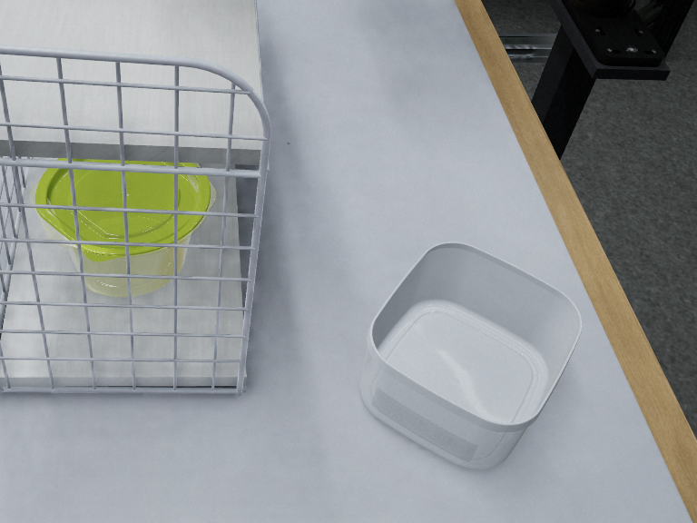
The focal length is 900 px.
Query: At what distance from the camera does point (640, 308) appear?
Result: 1.57 m
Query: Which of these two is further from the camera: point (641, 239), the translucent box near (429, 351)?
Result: point (641, 239)
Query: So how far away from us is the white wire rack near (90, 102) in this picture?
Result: 0.42 m
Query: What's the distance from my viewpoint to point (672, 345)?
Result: 1.52 m
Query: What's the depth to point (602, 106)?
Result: 1.95 m
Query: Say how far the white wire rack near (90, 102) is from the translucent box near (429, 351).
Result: 0.29 m
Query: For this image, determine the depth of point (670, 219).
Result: 1.74 m
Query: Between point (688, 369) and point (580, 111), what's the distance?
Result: 0.65 m
